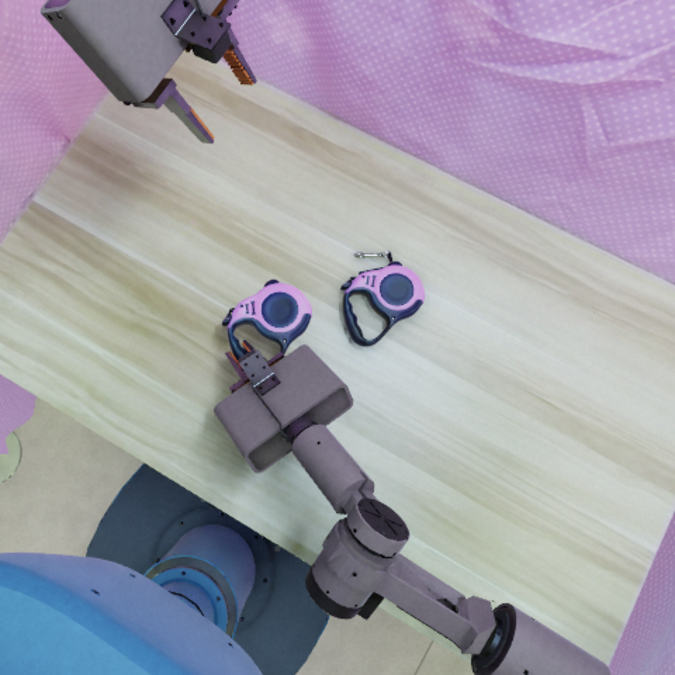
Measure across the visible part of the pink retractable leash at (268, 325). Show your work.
Physical size ~ 8.6 cm
Opposite edges: (247, 296), (286, 349)
Apparent size = sqrt((286 - 247)**2 + (349 - 296)**2) = 66 px
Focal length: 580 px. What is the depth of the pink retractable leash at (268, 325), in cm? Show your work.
Distance = focal length * physical size / apparent size = 580 * 8.6 / 66 = 75.6 cm
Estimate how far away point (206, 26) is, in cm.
44.4
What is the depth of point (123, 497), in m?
1.253
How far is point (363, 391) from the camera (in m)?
0.817
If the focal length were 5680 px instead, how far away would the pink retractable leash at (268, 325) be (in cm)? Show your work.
Distance = focal length * physical size / apparent size = 5680 * 8.6 / 66 = 740.1 cm
